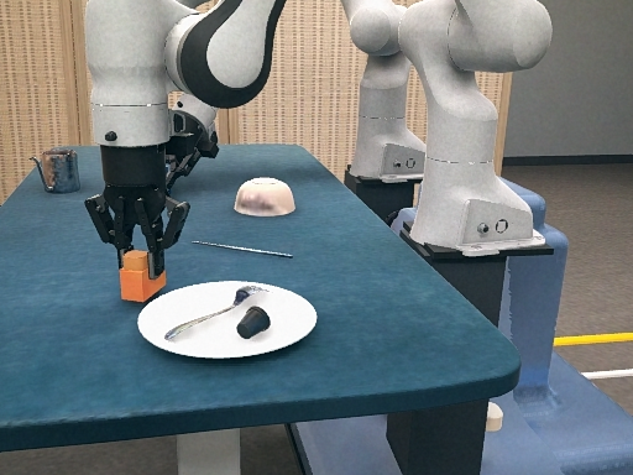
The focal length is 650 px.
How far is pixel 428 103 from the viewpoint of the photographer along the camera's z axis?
1038 mm

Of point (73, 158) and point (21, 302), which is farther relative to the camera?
point (73, 158)

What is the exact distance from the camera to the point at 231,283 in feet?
2.812

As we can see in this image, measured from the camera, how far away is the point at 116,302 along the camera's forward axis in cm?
83.5

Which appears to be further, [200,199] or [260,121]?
[260,121]

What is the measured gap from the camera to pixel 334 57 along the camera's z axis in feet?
7.412

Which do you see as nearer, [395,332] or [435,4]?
[395,332]

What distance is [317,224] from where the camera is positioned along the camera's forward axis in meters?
1.182

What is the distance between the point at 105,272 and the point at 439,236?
1.697ft

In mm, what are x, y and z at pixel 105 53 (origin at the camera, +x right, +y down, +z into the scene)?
(-230, -201, 712)

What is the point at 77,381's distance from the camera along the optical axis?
25.59 inches

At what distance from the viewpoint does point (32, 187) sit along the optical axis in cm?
138.4

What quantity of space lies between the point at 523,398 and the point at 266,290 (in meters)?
0.816

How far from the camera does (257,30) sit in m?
0.693

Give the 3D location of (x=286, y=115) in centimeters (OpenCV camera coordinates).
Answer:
(-10.7, -43.1, 230.4)

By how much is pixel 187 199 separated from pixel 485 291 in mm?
618

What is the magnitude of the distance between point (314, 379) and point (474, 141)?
51.3 cm
